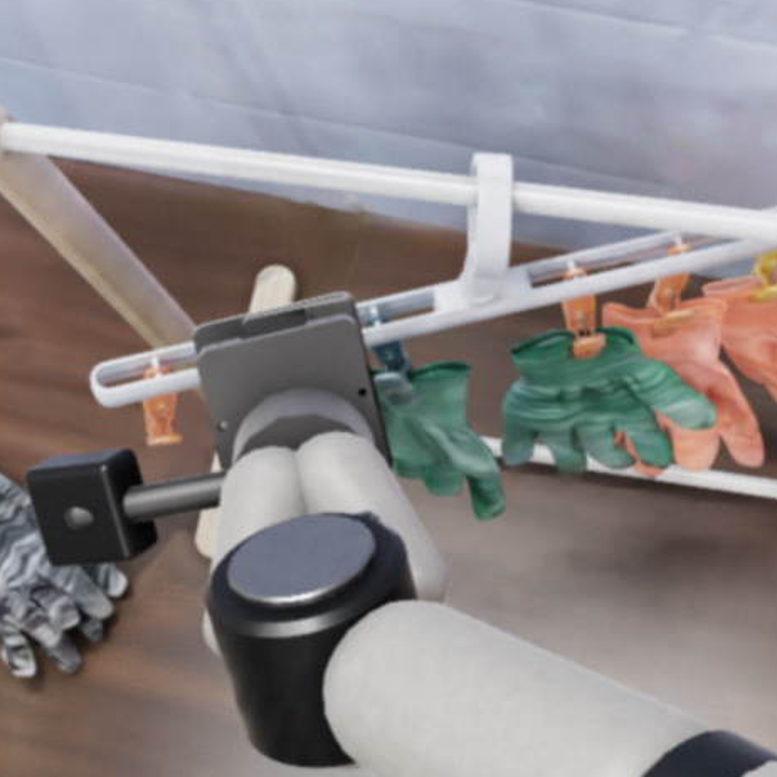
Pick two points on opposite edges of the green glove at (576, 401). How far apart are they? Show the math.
True span: about 11.2 cm
Edge pixels: (503, 406), (702, 393)
Apparent span = sqrt((702 - 503)^2 + (406 - 393)^2) = 199 px
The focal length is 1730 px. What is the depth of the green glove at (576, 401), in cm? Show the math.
Distance from the camera = focal length * true span / apparent span = 1730 * 11.2 / 199 = 97.4 cm
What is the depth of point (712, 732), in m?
0.428
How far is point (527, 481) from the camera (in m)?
1.199
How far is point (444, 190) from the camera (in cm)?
76.7
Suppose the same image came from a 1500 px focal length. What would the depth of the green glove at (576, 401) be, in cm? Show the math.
Distance from the camera = focal length * true span / apparent span = 1500 * 11.2 / 199 = 84.4 cm
